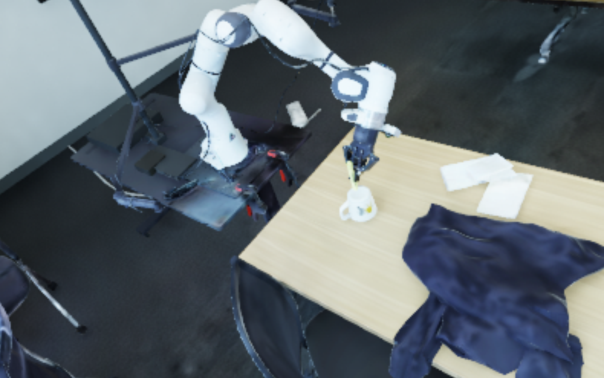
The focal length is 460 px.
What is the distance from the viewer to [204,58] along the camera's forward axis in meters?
1.557

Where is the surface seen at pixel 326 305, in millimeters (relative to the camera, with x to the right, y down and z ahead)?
(71, 349, 1357)

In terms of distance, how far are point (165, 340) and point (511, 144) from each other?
2164 millimetres

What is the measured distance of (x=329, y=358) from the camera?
1.493 m

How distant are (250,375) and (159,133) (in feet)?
4.017

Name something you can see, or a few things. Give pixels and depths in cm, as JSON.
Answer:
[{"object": "white cup", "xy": [367, 207], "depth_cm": 151.4}, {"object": "dark blue cloth", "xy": [471, 303], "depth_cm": 118.0}, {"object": "white folded paper", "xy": [462, 179], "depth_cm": 155.4}]

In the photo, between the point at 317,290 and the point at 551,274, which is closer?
the point at 551,274

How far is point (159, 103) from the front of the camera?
255.8cm

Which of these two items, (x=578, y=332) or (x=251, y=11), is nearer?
(x=578, y=332)

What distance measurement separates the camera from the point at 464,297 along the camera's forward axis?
47.00 inches

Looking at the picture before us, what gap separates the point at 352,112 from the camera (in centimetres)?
138.2

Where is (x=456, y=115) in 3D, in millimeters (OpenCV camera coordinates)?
(962, -454, 2937)

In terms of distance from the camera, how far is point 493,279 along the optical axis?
121.3 centimetres

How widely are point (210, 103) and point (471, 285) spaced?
105.6 centimetres

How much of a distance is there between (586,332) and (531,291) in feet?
0.494

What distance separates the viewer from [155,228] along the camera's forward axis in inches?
114.49

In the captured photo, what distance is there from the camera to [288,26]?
137.0cm

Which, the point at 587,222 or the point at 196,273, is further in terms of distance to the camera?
the point at 196,273
